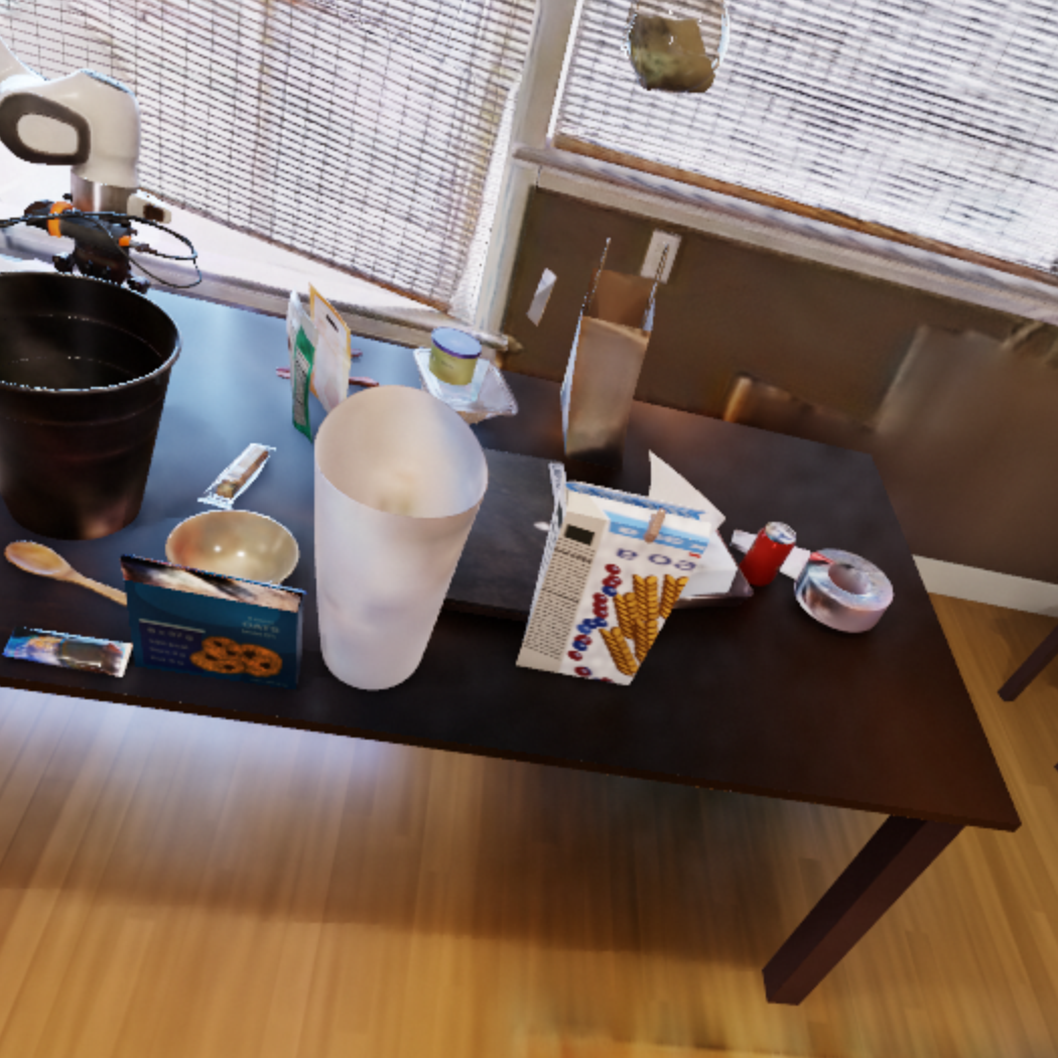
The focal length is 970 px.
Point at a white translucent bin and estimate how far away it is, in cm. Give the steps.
Pixel: (410, 456)
Edge pixels: (401, 384), (401, 681)
Apparent span = 681 - 384 = 297 px
Actual span: about 37.7 cm
Depth = focal length * actual span / apparent span = 970 * 37.7 / 297 = 123.1 cm
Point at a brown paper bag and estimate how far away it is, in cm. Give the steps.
Pixel: (611, 299)
Edge pixels: (585, 461), (624, 274)
Apparent span = sqrt((624 - 585)^2 + (461 - 274)^2) = 191 px
Actual span: about 34.8 cm
Depth = focal length * actual span / apparent span = 970 * 34.8 / 191 = 176.7 cm
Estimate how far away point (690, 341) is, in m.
2.508
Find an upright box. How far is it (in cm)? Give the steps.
Pixel: (248, 619)
Edge pixels: (127, 609), (302, 635)
Apparent span = sqrt((302 - 127)^2 + (635 - 609)^2) = 177 px
Actual span: about 19.8 cm
Depth = focal length * actual span / apparent span = 970 * 19.8 / 177 = 108.5 cm
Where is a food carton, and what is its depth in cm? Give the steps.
Pixel: (613, 559)
Edge pixels: (540, 569), (674, 602)
Apparent span = sqrt((674 - 540)^2 + (602 - 569)^2) = 138 px
Actual span: about 18.2 cm
Depth = focal length * actual span / apparent span = 970 * 18.2 / 138 = 127.9 cm
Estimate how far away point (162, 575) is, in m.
1.092
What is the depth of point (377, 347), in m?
1.857
